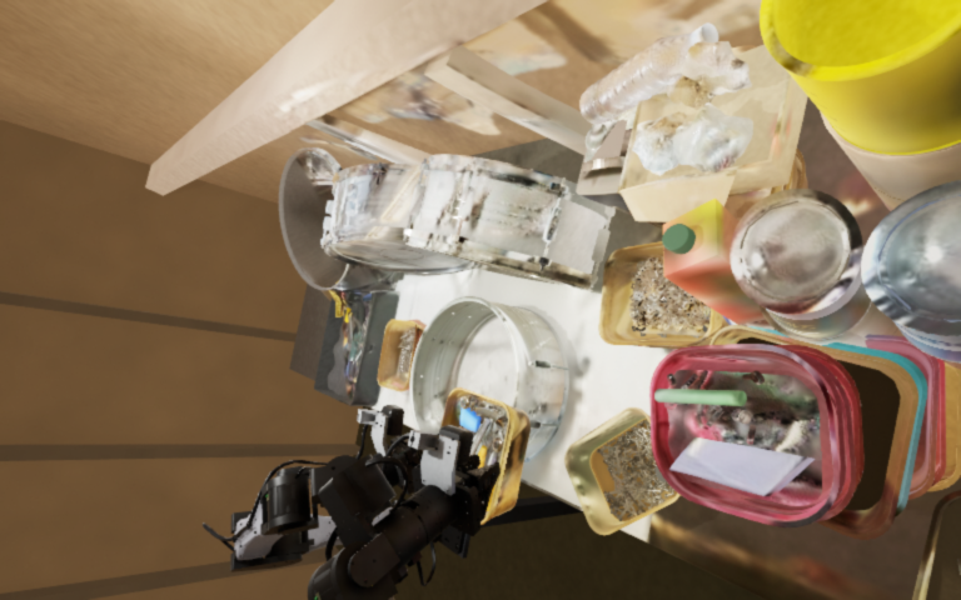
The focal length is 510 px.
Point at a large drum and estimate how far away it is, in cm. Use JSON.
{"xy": [541, 223], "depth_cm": 76.8}
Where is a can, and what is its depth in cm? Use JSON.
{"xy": [816, 324], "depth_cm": 43.6}
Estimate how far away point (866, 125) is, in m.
0.406
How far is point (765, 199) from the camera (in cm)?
43.3
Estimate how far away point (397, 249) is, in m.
1.149
